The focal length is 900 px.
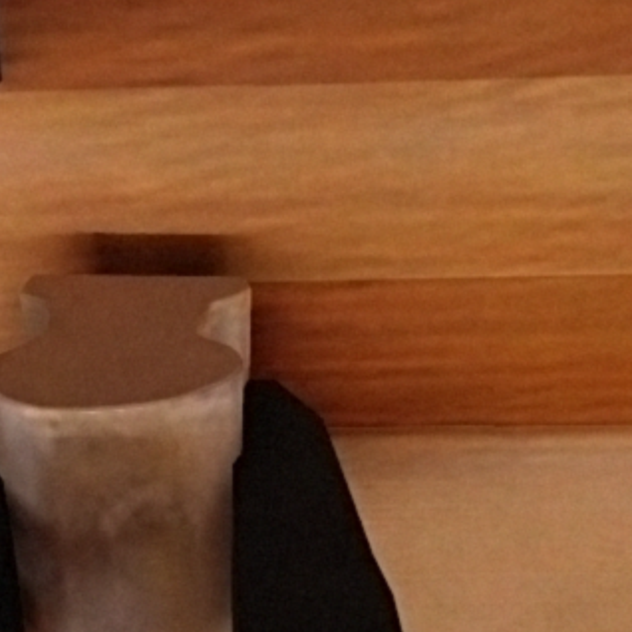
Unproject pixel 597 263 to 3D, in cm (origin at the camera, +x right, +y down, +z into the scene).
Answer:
(4.2, -0.8, 14.2)

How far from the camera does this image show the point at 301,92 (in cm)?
12.5

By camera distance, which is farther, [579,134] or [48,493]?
[579,134]

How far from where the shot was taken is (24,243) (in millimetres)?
133

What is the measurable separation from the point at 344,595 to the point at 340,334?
2.12 inches

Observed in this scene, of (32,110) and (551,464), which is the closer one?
(32,110)

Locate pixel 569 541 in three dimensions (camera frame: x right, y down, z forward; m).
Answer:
(0.045, 0.040, 0.169)

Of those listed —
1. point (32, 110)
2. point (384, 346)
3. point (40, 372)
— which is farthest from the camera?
point (384, 346)

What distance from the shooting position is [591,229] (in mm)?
139

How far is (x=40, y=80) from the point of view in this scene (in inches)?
4.76

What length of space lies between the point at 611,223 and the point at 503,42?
3.3cm

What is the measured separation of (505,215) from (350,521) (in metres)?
0.055

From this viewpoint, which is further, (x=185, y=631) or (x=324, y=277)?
(x=324, y=277)

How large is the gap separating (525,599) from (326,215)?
0.286ft

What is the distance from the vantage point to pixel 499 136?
5.15 inches

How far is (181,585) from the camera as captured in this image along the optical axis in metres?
0.112

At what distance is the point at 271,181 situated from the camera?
5.17 inches

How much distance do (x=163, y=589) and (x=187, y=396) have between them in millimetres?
28

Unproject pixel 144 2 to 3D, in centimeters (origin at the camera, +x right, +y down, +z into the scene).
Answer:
(-2.3, -4.2, 11.7)

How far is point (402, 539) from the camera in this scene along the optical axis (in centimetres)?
16.7

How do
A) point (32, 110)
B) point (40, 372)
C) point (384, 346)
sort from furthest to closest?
point (384, 346)
point (32, 110)
point (40, 372)

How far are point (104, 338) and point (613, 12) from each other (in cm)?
8.0

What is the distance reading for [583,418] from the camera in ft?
0.513
